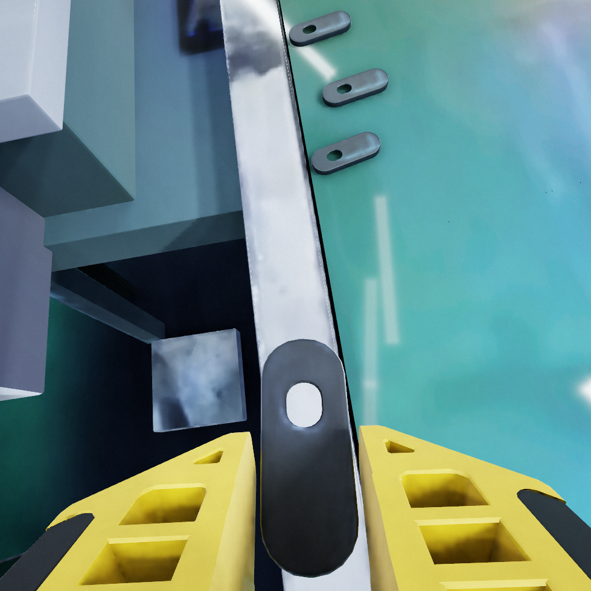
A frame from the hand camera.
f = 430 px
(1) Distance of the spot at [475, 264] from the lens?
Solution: 26.7 cm
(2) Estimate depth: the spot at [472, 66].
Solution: 31.4 cm
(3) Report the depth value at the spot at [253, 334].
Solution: 102.7 cm
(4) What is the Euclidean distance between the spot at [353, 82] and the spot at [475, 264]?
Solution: 16.0 cm
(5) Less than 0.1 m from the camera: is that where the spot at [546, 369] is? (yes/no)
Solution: no
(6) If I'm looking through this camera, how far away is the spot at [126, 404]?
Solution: 101.2 cm
